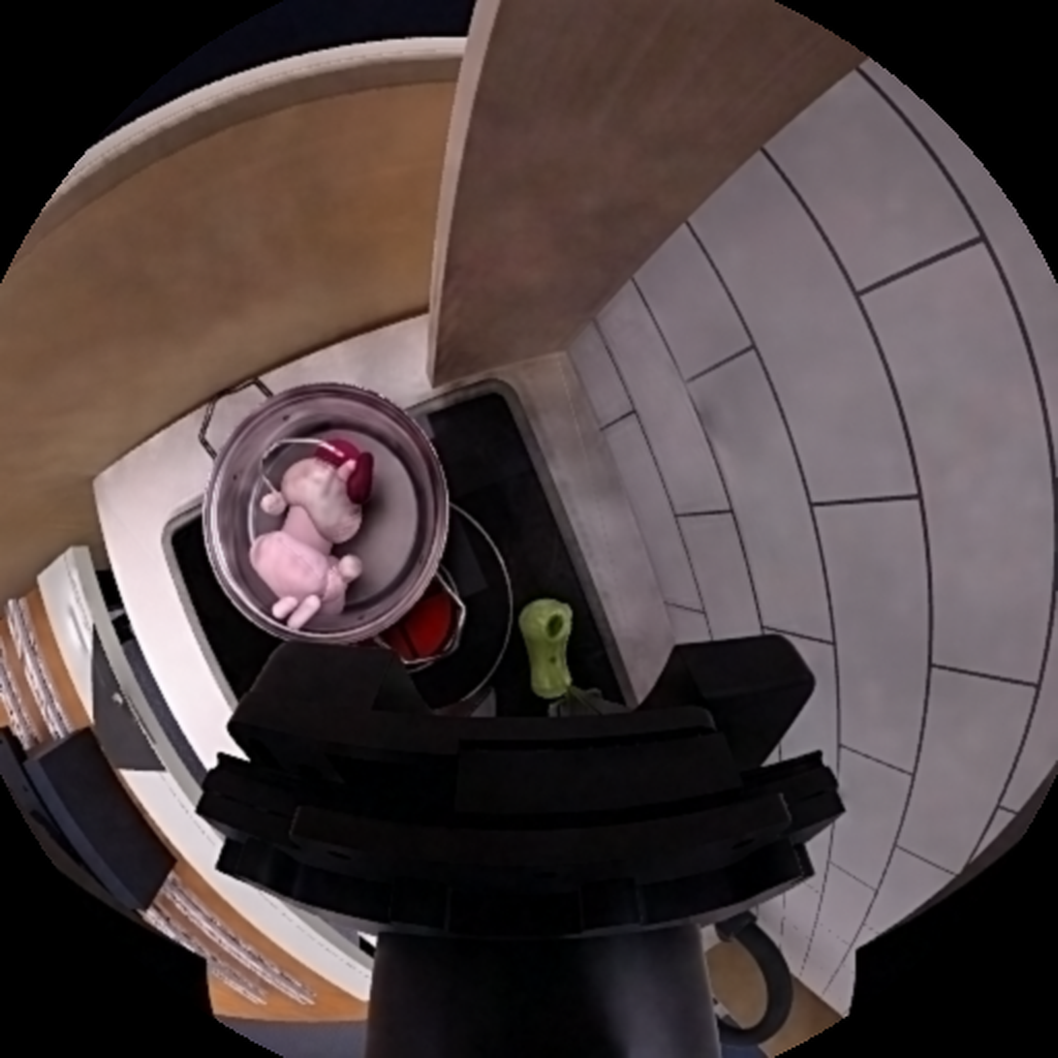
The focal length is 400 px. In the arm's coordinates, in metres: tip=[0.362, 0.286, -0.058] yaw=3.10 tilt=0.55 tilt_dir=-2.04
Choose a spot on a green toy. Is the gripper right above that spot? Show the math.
Green toy: at (544, 641)
Spot straight below the gripper: (517, 675)
Offset right in the picture ≈ 0.007 m
Offset up in the picture ≈ 0.020 m
Picture right, in the arm's axes = (cos(yaw), sin(yaw)) = (cos(3.10), sin(3.10)) = (-0.999, 0.042)
Picture up, in the arm's axes = (-sin(yaw), cos(yaw)) = (-0.042, -0.999)
Move = offset right · picture right + offset up · picture up = 0.007 · (-0.999, 0.042) + 0.020 · (-0.042, -0.999) = (-0.008, -0.020) m
Target = tip + move = (0.362, 0.286) + (-0.008, -0.020) = (0.354, 0.266) m
Distance to move = √((-0.008)² + (-0.020)²) = 0.022 m
Lined up (within 0.02 m)? 0.022 ≥ 0.02, so no
